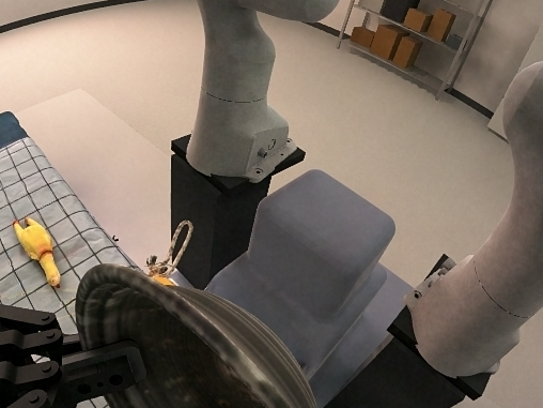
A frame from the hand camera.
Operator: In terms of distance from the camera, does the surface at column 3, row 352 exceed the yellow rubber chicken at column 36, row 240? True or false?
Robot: False.
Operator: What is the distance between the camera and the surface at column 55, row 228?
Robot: 49 centimetres.
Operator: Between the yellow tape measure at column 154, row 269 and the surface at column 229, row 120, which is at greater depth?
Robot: The surface at column 229, row 120.
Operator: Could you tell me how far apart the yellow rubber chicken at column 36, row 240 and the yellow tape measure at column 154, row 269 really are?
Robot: 18 centimetres.
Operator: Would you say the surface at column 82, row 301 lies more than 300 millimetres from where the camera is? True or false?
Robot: False.
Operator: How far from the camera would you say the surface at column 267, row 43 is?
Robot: 52 centimetres.
